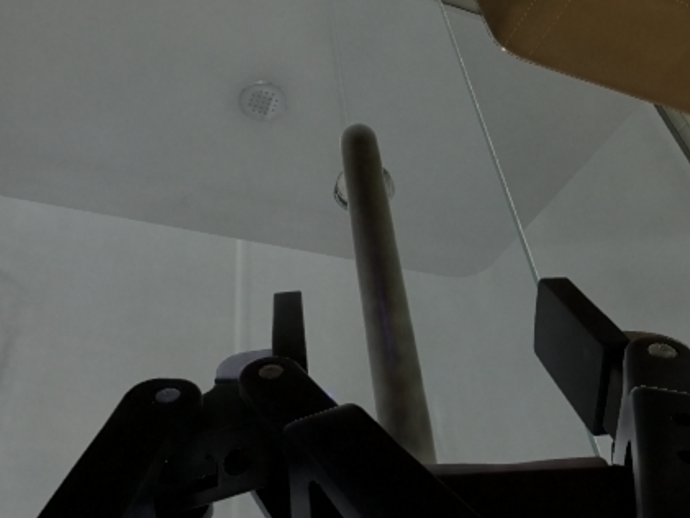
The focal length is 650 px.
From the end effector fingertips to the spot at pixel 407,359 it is seven centimetres.
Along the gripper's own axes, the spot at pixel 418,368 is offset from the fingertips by one centimetre right, five centimetres down and five centimetres forward.
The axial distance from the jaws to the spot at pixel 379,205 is twelve centimetres.
